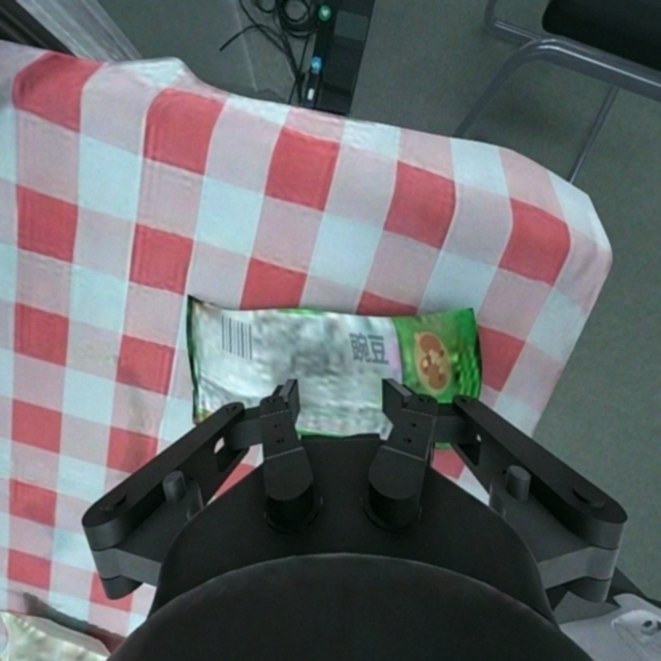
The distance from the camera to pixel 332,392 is 13.6 cm.
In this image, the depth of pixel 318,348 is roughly 13.5 cm.
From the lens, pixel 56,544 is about 19.8 cm away.
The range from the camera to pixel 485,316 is 15.0 cm.
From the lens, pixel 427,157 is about 15.6 cm away.
